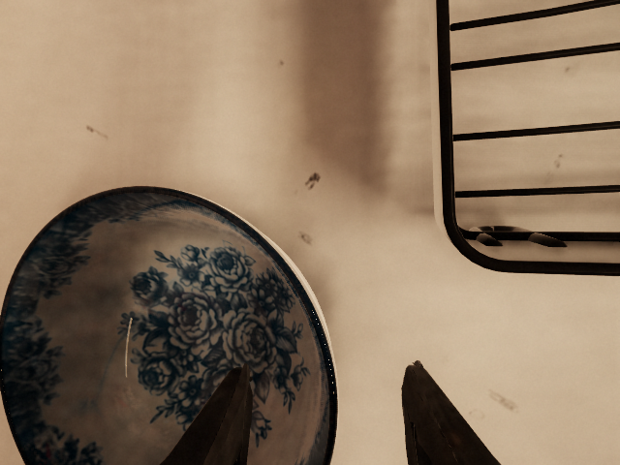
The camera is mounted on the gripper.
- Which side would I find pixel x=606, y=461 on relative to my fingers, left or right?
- Confirmed: right.
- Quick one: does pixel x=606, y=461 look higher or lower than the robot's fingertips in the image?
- Pixel x=606, y=461 is lower in the image.
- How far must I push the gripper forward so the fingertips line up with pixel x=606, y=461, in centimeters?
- Close to 0.7 cm.
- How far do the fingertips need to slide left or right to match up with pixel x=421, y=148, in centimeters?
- Around 3.7 cm to the right.
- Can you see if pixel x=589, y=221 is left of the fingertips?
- No.
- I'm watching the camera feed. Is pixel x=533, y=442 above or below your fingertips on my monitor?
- Pixel x=533, y=442 appears below the fingertips in the 2D image.
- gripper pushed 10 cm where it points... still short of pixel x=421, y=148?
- No.
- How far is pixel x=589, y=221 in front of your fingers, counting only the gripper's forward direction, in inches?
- 1.9 in.
